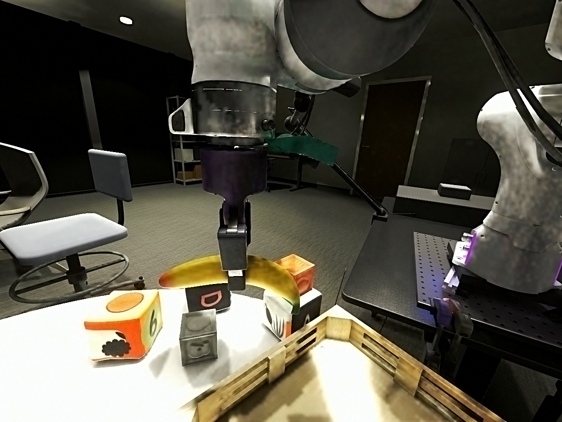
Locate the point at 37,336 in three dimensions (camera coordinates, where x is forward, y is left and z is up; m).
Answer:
(0.393, 0.417, -0.215)

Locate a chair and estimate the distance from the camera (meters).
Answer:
(54, 238), 1.119 meters

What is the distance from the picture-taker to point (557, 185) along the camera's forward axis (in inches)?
16.12

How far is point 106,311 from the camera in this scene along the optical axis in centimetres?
34.7

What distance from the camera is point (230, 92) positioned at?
0.674ft

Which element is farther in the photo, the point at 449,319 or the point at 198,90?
the point at 449,319

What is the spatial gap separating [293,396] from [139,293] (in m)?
0.289

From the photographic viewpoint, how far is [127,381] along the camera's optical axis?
33.0 centimetres

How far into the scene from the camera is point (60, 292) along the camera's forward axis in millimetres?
1585

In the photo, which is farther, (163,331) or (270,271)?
(163,331)

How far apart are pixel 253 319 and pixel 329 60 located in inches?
17.45

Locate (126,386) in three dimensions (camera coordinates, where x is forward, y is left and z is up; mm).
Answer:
(323, 218, -247)

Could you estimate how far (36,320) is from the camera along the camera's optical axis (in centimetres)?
42.6

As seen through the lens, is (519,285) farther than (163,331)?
Yes

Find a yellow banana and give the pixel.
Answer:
(275, 276)

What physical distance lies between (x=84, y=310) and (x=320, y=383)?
468mm

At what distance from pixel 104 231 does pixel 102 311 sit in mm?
1100

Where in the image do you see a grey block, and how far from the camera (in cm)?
[205,328], 36.2 cm

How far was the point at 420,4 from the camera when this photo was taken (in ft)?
0.454

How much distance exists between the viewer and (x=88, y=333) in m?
0.333
